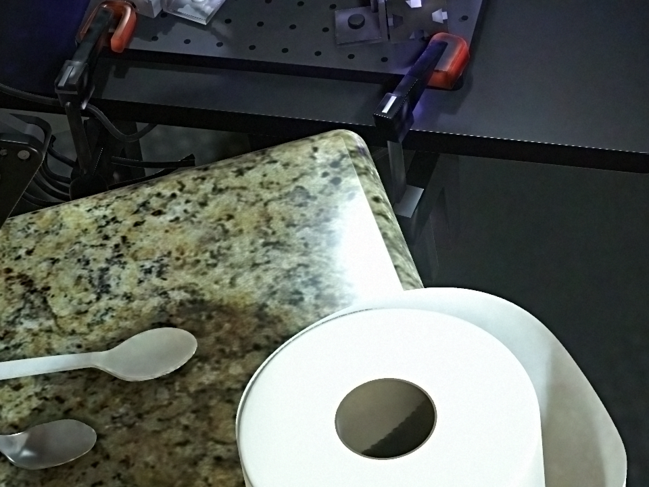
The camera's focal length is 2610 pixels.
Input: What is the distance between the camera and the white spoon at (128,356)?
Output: About 4.9 feet from the camera.
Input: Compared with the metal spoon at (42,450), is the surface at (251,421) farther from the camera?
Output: no
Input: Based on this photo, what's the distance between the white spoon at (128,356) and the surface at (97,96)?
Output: Around 1.7 feet, point to point.
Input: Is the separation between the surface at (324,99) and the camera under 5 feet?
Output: no
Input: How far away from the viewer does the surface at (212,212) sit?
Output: Maybe 5.1 feet.
